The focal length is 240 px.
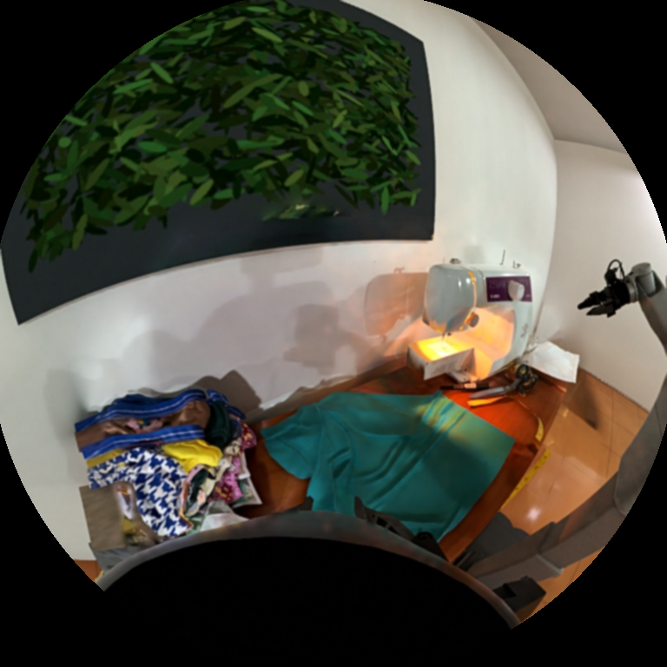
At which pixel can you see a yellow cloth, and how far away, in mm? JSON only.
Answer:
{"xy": [181, 453], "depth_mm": 246}

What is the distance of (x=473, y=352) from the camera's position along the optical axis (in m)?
0.553

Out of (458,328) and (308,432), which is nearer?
(308,432)

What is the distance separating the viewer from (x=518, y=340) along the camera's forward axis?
517 millimetres

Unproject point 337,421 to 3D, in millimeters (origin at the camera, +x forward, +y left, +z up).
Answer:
(465, -8, -181)

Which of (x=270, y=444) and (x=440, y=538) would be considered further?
(x=270, y=444)

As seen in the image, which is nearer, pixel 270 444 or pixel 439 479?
pixel 439 479

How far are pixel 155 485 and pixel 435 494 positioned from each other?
42.0 cm

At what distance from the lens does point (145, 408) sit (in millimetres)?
302

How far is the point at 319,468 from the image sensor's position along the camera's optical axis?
368 mm

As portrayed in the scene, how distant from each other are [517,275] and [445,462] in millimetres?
479

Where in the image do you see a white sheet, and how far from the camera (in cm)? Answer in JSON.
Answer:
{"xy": [539, 356], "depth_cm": 55.5}

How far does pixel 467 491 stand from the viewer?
0.298m

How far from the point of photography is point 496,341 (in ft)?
1.811

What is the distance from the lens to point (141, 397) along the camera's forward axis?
0.332 metres

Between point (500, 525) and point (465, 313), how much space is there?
1.093m

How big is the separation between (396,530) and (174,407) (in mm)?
387

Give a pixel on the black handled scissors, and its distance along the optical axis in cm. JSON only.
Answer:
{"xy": [516, 383], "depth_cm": 50.6}

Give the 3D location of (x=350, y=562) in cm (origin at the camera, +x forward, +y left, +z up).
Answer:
(2.4, -0.3, -3.4)

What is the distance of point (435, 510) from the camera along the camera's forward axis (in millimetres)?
282
